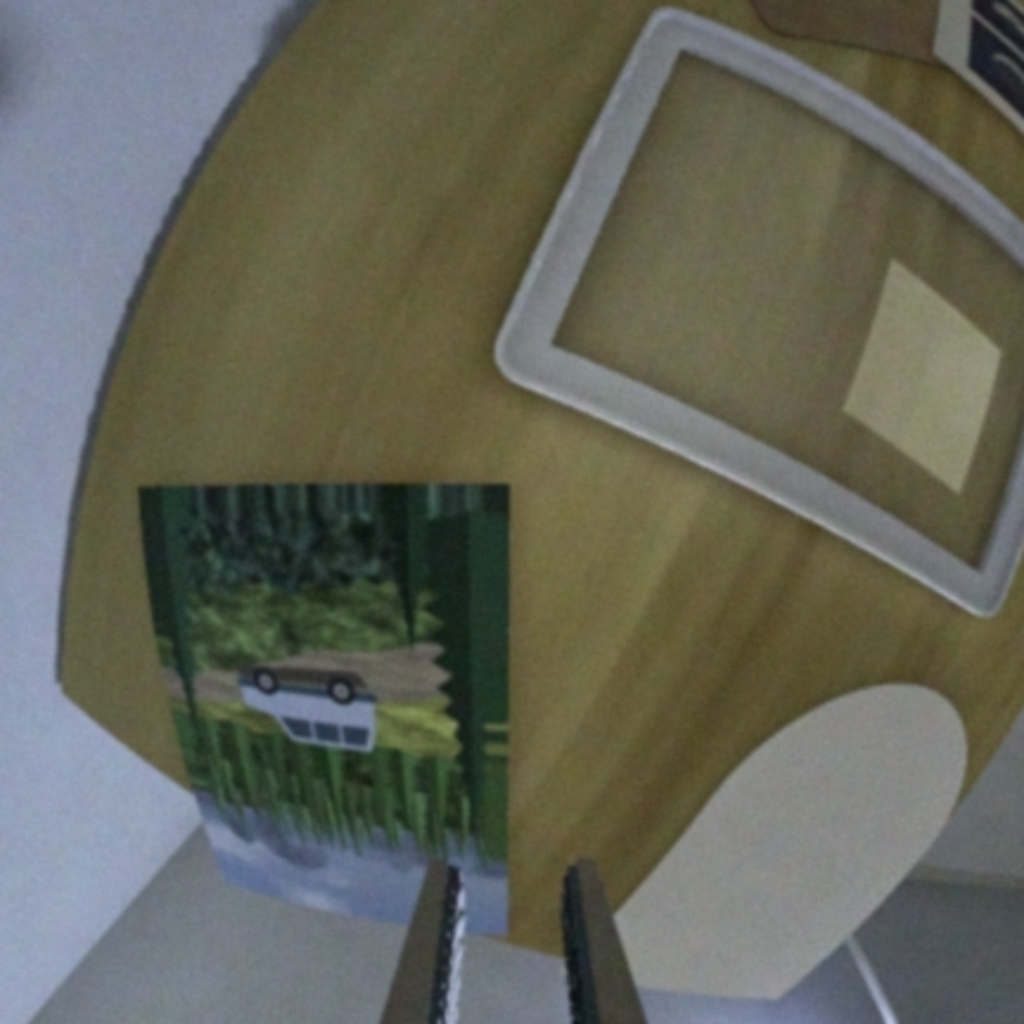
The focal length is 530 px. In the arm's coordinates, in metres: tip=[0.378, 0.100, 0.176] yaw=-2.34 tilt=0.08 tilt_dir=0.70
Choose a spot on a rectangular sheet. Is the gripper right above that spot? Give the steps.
Rectangular sheet: at (337, 754)
Going straight down, the gripper lands at: (528, 729)
Error right in the picture: about -0.074 m
Error up in the picture: about -0.016 m
Picture right, in the arm's axes = (cos(yaw), sin(yaw)) = (cos(-2.34), sin(-2.34)) = (-0.696, -0.718)
Picture up, in the arm's axes = (-sin(yaw), cos(yaw)) = (0.718, -0.696)
Move = error right * picture right + error up * picture up = -0.074 * (-0.696, -0.718) + (-0.016) * (0.718, -0.696) = (0.040, 0.064) m
New position = tip + move = (0.378, 0.100) + (0.040, 0.064) = (0.418, 0.164) m
Distance to move = sqrt(0.040^2 + 0.064^2) = 0.075 m
Lined up (within 0.02 m)? 0.075 >= 0.02, so no
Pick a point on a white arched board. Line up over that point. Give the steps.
White arched board: at (752, 878)
Going straight down, the gripper lands at: (528, 729)
Error right in the picture: about 0.102 m
Error up in the picture: about -0.084 m
Picture right, in the arm's axes = (cos(yaw), sin(yaw)) = (cos(-2.34), sin(-2.34)) = (-0.696, -0.718)
Picture up, in the arm's axes = (-sin(yaw), cos(yaw)) = (0.718, -0.696)
Move = error right * picture right + error up * picture up = 0.102 * (-0.696, -0.718) + (-0.084) * (0.718, -0.696) = (-0.131, -0.015) m
New position = tip + move = (0.378, 0.100) + (-0.131, -0.015) = (0.247, 0.085) m
Distance to move = sqrt((-0.131)^2 + (-0.015)^2) = 0.132 m
Lined up before moving (within 0.02 m)? 0.132 >= 0.02, so no
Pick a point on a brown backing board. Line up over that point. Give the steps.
Brown backing board: at (795, 5)
Going straight down, the gripper lands at: (528, 729)
Error right in the picture: about 0.117 m
Error up in the picture: about 0.300 m
Picture right, in the arm's axes = (cos(yaw), sin(yaw)) = (cos(-2.34), sin(-2.34)) = (-0.696, -0.718)
Picture up, in the arm's axes = (-sin(yaw), cos(yaw)) = (0.718, -0.696)
Move = error right * picture right + error up * picture up = 0.117 * (-0.696, -0.718) + 0.300 * (0.718, -0.696) = (0.134, -0.293) m
New position = tip + move = (0.378, 0.100) + (0.134, -0.293) = (0.512, -0.193) m
Distance to move = sqrt(0.134^2 + (-0.293)^2) = 0.322 m
Lined up before moving (within 0.02 m)? 0.322 >= 0.02, so no
